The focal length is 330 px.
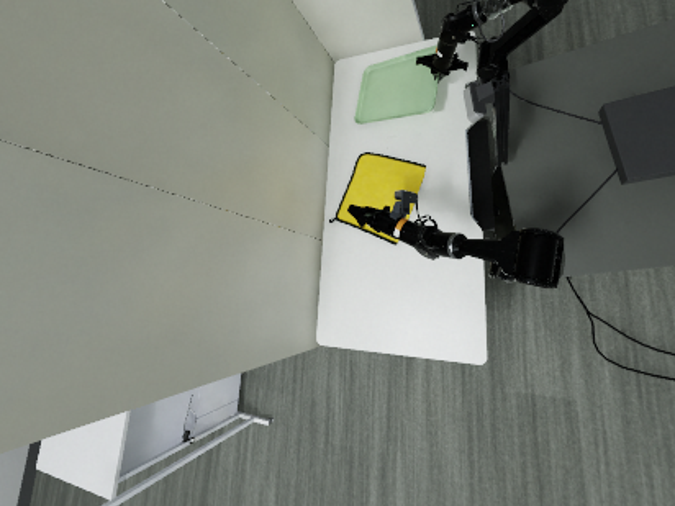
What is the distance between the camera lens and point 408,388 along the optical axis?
1849 millimetres

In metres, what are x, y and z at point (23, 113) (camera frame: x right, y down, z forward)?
(-0.451, -0.208, 0.494)

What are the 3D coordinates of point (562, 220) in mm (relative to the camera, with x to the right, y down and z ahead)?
(687, -104, 922)

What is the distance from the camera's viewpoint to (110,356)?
0.644 metres

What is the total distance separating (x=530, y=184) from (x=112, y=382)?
114.6 cm

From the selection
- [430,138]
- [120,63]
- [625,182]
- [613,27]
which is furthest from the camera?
[613,27]

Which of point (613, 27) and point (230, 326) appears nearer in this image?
point (230, 326)

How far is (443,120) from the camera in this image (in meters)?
1.122

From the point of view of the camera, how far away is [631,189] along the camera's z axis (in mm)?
845

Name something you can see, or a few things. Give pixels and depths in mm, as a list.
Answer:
- green tray (385, 84): 1195 mm

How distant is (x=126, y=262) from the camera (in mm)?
650

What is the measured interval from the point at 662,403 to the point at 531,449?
0.585m

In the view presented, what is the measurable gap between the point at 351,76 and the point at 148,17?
863 millimetres

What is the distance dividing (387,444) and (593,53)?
1.985 meters

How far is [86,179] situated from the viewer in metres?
0.575

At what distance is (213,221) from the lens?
0.824 metres

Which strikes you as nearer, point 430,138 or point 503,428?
point 430,138

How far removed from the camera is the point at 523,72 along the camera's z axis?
0.993 m
